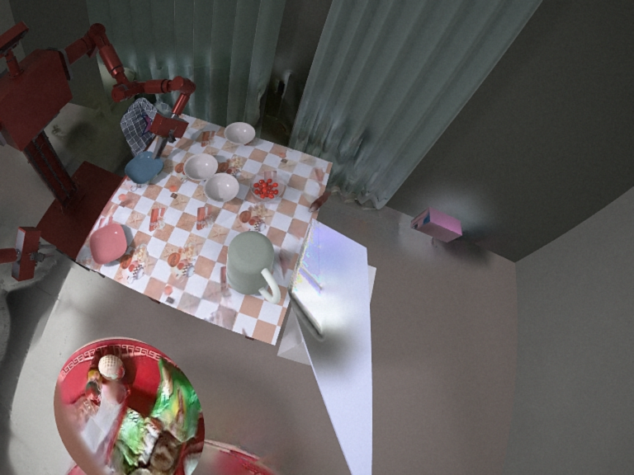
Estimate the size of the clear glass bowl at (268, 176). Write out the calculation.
True size ≈ 13.2 cm
Edges: (250, 191), (283, 180)
Size in pixels = √((283 - 250)² + (191 - 180)²) = 35 px
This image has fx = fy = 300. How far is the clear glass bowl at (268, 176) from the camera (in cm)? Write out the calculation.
Depth = focal length × true size / size in pixels = 300 × 13.2 / 35 = 113.1 cm
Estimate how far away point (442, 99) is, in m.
1.224
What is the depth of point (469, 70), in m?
1.039
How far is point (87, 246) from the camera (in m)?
0.864
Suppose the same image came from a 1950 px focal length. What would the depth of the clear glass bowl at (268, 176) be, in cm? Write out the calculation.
Depth = focal length × true size / size in pixels = 1950 × 13.2 / 35 = 735.4 cm
